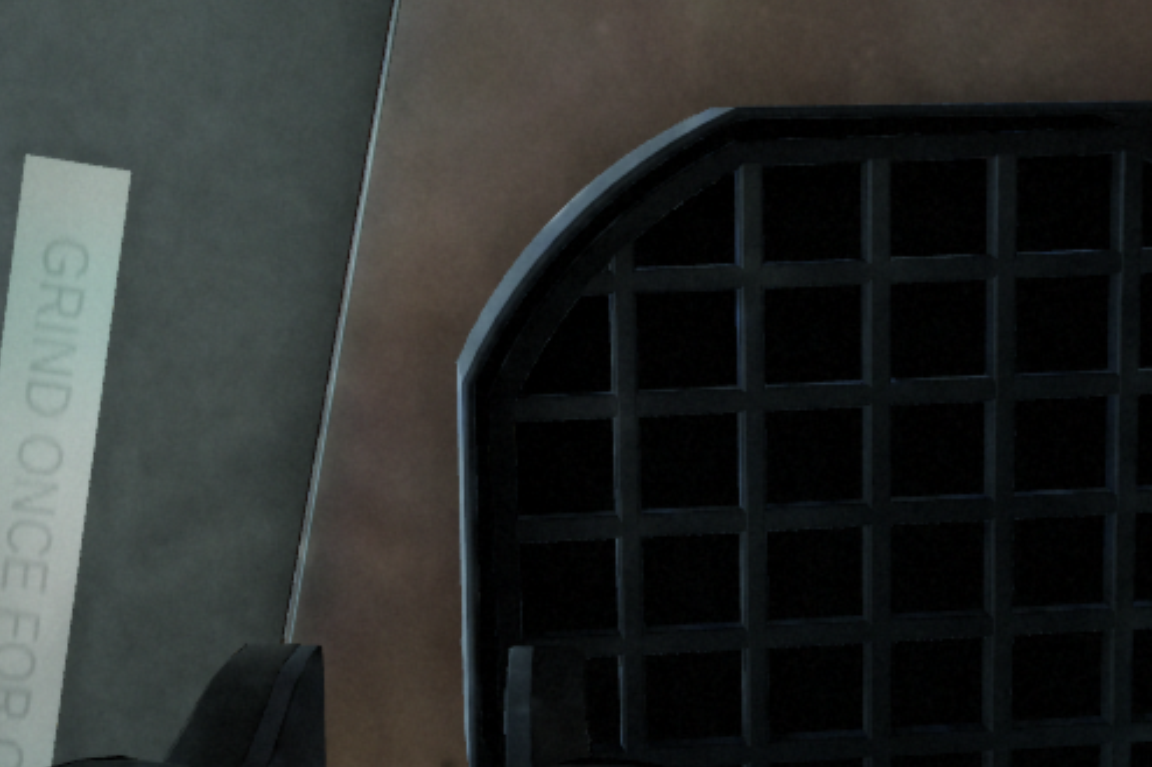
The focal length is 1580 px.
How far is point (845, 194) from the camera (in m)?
0.187
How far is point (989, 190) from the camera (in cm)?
17.5
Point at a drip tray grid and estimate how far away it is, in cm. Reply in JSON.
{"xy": [754, 516], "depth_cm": 17.8}
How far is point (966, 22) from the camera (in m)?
0.212
